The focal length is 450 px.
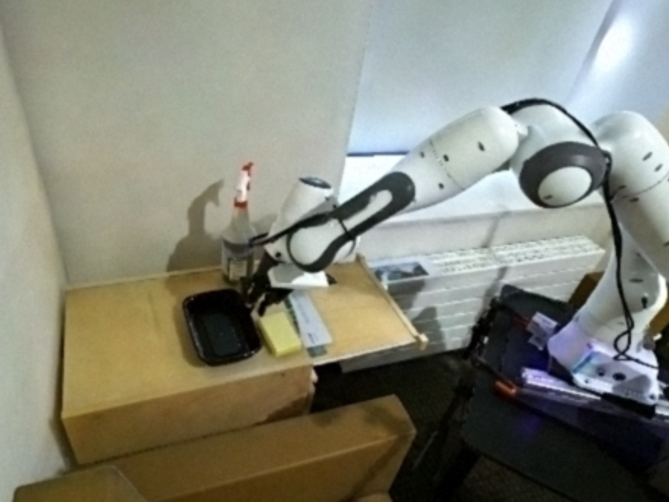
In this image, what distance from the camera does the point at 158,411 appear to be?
89.5 cm

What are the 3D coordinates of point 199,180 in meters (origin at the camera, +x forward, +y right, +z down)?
(1.164, -0.361, -0.186)

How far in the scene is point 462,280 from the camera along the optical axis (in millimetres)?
1647

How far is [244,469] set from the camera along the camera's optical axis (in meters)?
0.830

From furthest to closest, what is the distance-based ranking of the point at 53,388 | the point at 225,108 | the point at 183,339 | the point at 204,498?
1. the point at 225,108
2. the point at 183,339
3. the point at 53,388
4. the point at 204,498

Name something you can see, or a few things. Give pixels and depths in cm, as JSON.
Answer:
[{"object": "yellow sponge", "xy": [285, 336], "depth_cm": 103.5}, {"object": "sticker", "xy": [409, 271], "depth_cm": 157.0}, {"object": "black tray", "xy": [209, 324], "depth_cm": 104.8}]

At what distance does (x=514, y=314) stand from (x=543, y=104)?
2.011 feet

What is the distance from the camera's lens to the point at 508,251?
5.830ft

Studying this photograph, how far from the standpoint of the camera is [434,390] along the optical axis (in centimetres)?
195.5

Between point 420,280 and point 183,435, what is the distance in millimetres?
911

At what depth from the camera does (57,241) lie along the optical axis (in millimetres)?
1079

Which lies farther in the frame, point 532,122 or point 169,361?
point 169,361

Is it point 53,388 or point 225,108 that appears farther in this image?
point 225,108

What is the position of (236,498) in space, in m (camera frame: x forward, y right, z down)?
(0.849, -0.196, 0.488)

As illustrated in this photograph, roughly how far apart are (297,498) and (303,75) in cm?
98.2

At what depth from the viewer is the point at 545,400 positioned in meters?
1.015

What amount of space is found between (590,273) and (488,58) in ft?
3.142

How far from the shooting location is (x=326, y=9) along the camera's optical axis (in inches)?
41.23
